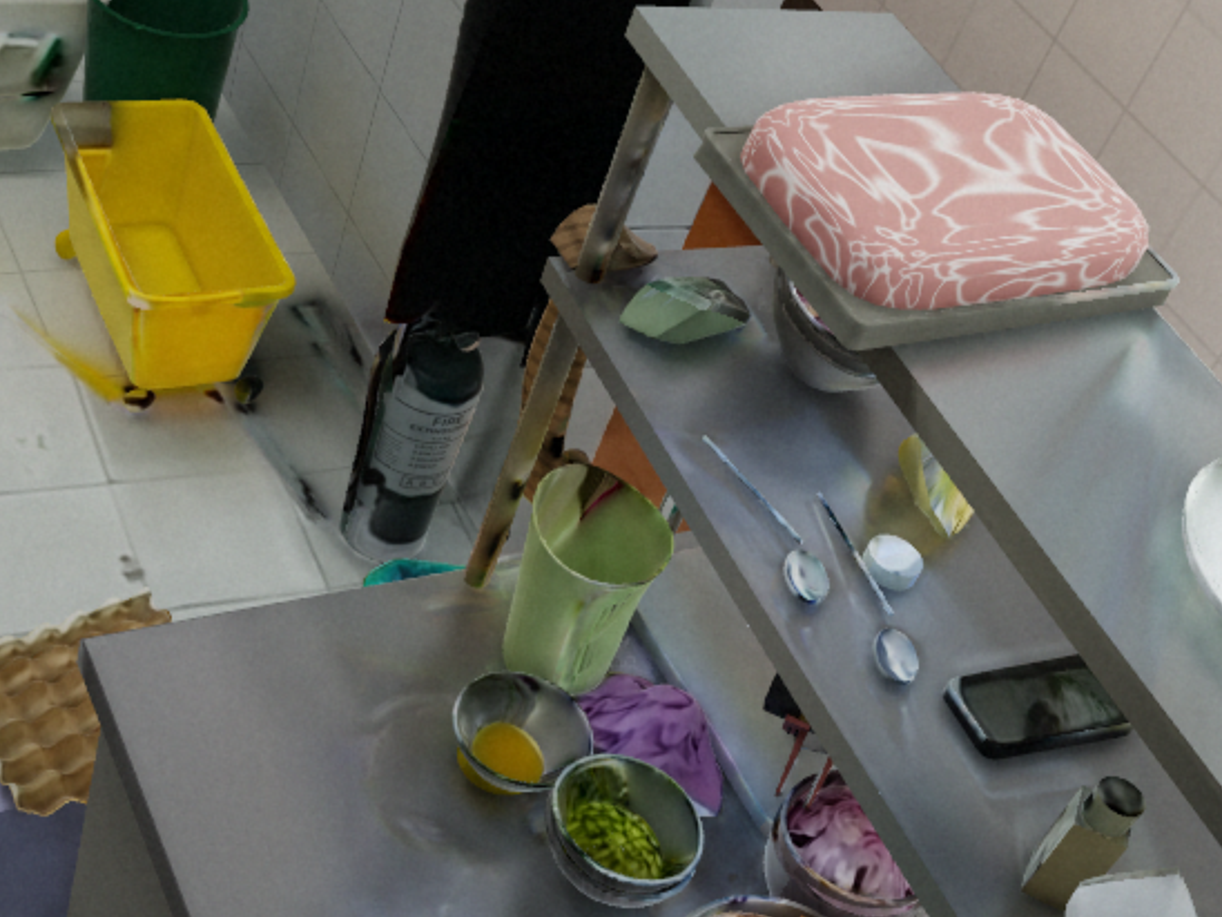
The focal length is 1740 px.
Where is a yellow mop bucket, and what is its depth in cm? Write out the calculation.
Location: (175, 333)
Opposite edges: (103, 100), (227, 381)
Apparent span = sqrt((227 - 103)^2 + (381 - 100)^2) = 307 px
Actual span ≈ 56.9 cm
Depth = focal length * actual span / apparent span = 1740 * 56.9 / 307 = 322.5 cm
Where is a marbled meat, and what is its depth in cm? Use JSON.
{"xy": [993, 226], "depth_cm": 131.5}
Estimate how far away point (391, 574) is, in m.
2.521
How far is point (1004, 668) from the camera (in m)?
1.482
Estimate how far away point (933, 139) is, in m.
1.375
